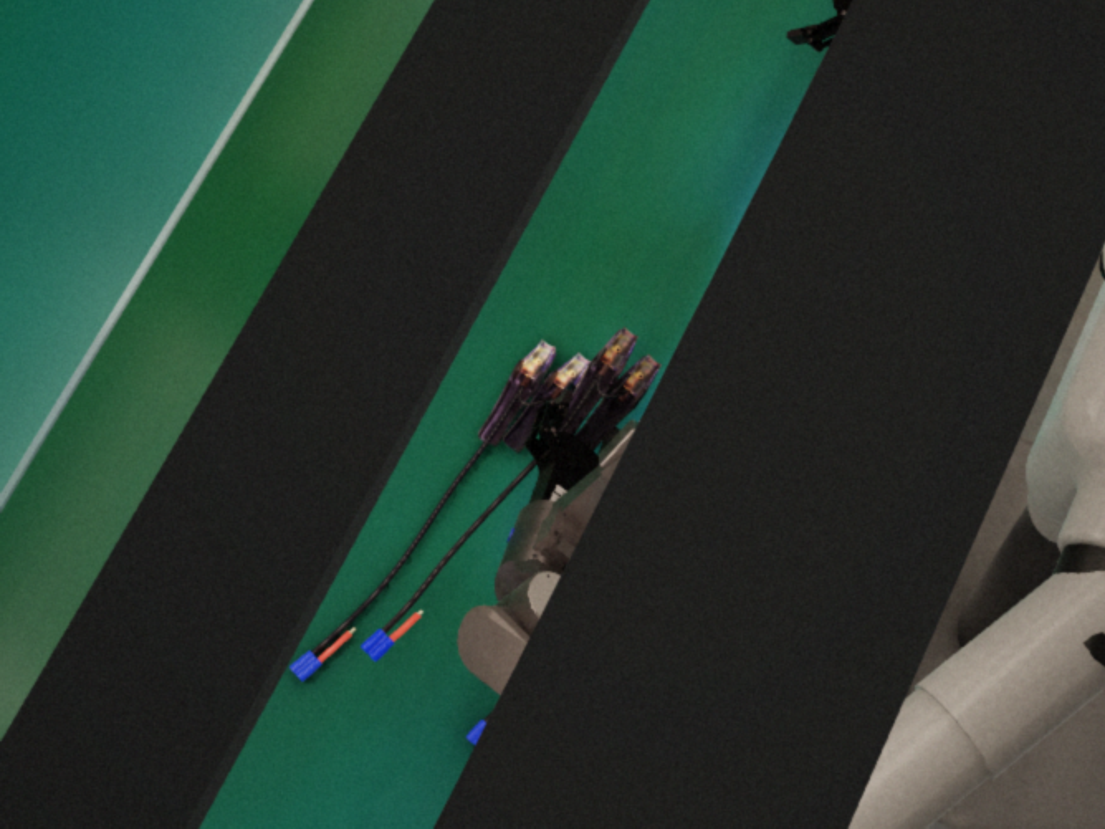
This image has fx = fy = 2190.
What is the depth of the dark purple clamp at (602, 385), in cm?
204.4
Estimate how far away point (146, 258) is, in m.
2.219
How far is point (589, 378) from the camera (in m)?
2.044
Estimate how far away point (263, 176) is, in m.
2.257
